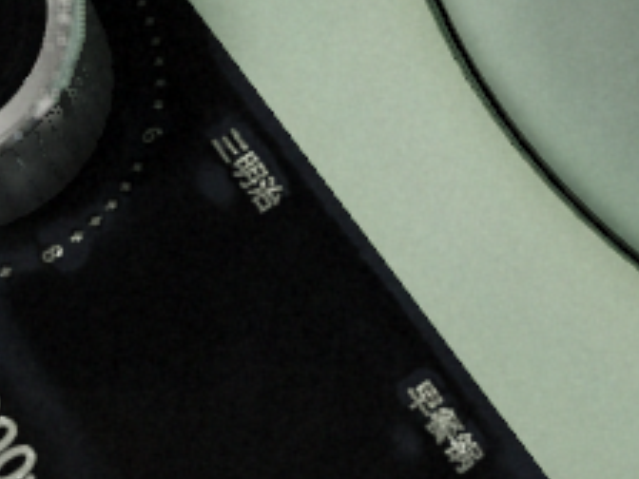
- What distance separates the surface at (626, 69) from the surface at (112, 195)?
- Approximately 6.3 cm.
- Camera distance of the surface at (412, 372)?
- Approximately 17.8 cm.
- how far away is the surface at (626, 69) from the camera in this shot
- Approximately 14.4 cm.
